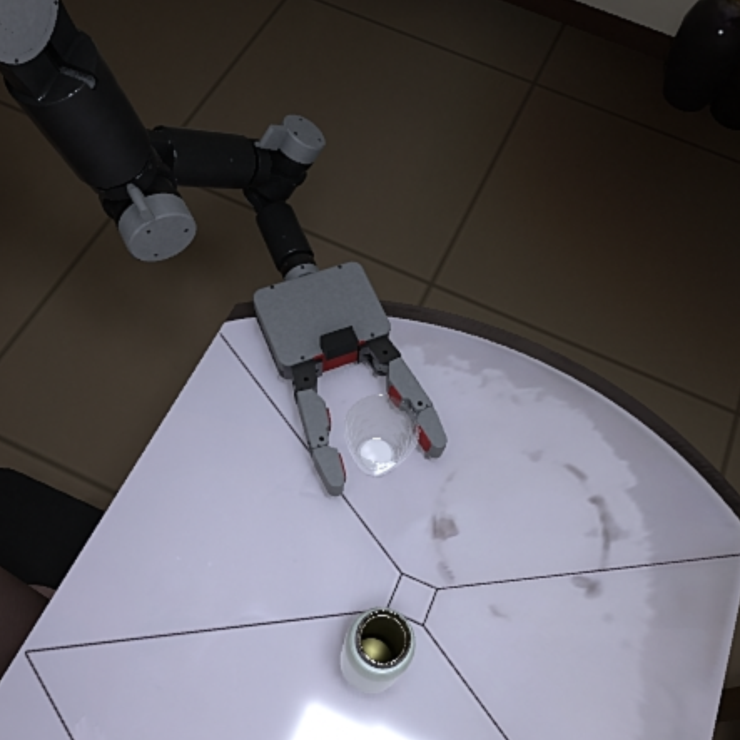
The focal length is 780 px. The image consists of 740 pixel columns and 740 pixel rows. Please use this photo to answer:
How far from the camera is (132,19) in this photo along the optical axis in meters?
2.31

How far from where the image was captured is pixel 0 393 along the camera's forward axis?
5.698ft

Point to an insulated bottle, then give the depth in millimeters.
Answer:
(368, 642), 831 millimeters

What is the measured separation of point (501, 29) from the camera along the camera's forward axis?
2410 millimetres

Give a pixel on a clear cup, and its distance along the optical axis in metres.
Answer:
(371, 446), 0.934 metres

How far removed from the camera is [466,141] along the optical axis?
2.19 metres

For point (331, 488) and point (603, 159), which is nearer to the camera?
point (331, 488)

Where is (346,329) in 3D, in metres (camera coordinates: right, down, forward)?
(-0.027, -0.047, 0.916)

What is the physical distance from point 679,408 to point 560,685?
1168 mm

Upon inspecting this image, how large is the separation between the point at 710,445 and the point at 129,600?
1429 millimetres

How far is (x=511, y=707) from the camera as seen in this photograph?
0.82 m

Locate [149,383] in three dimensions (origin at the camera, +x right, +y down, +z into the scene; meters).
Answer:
(-0.499, 0.030, 1.773)

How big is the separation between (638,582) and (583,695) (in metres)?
0.15

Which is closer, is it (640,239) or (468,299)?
(468,299)

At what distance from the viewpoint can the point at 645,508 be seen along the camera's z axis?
93.2 centimetres

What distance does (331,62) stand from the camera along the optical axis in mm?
2288

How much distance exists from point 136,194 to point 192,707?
1.708ft

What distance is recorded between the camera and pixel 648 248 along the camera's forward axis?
205.8cm

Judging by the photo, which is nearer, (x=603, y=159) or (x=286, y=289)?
(x=286, y=289)
